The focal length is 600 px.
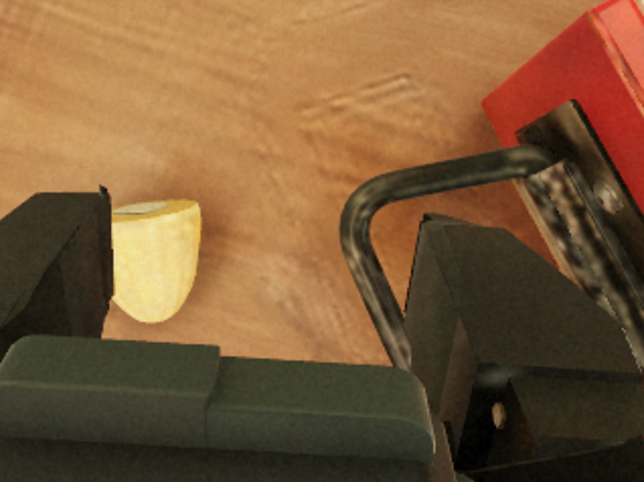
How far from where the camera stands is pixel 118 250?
0.545 feet

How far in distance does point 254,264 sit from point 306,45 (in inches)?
2.94

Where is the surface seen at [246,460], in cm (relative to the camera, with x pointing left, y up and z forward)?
(0.4, -1.1, 3.1)

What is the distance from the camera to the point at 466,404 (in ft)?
0.214

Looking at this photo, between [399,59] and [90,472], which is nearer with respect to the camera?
[90,472]

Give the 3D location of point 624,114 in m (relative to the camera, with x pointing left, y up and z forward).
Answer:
(-0.057, 0.025, 0.118)

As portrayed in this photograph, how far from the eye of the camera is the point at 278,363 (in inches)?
1.26

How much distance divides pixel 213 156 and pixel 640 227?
0.125 metres

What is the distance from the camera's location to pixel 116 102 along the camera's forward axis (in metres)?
0.198

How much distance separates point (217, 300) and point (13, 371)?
0.171 metres

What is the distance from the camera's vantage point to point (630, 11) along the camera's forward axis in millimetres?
111

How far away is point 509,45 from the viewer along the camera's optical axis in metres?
0.195

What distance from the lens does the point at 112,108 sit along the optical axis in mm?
198

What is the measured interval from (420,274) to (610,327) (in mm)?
30

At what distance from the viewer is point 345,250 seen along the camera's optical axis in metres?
0.157

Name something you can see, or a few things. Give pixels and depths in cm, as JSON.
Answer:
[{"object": "wooden drawer", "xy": [578, 150], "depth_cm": 14.2}]
